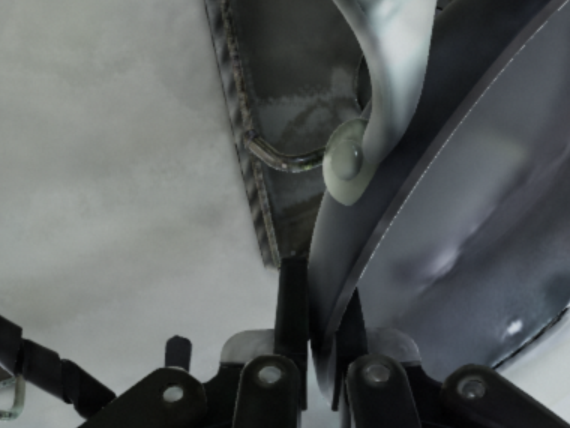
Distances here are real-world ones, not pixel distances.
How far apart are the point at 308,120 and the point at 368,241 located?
7.02 inches

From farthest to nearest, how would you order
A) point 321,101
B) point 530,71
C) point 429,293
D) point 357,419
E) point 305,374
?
point 321,101
point 429,293
point 530,71
point 305,374
point 357,419

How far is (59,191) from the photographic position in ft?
0.62

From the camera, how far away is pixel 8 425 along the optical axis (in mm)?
279

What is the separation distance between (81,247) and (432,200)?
0.537 feet

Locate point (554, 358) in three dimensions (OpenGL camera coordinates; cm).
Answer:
(17.2, -9.4, -25.2)

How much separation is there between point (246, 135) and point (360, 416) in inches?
6.05

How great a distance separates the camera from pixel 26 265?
204 millimetres

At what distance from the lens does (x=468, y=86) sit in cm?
7.0

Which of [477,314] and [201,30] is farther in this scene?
[477,314]

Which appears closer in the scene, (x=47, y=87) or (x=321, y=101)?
(x=47, y=87)

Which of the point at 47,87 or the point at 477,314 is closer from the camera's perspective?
the point at 47,87

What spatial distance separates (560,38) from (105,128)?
7.11 inches

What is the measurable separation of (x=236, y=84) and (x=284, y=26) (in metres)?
0.04

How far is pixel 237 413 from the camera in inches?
3.05

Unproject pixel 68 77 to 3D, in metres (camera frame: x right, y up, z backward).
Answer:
(-0.084, 0.052, -0.158)

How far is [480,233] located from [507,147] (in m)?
0.05

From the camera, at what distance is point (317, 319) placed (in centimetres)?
10.5

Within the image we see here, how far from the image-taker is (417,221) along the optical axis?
6.54 inches

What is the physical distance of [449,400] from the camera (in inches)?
3.10

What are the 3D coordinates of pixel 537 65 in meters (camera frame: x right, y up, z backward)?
(0.089, 0.052, -0.140)

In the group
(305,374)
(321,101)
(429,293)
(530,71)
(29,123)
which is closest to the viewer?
(305,374)

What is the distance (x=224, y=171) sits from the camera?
22.2 cm
